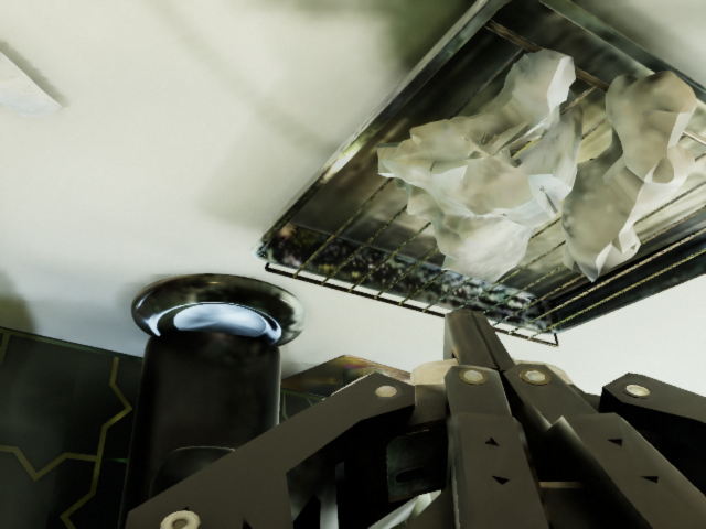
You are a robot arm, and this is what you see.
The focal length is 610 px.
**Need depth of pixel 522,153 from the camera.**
around 11.1 inches

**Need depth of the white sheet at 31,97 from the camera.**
around 11.5 inches

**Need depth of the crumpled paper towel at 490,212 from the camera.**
around 11.1 inches

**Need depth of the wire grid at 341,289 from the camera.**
around 17.5 inches

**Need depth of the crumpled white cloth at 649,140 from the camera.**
around 10.5 inches

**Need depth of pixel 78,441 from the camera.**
around 23.3 inches

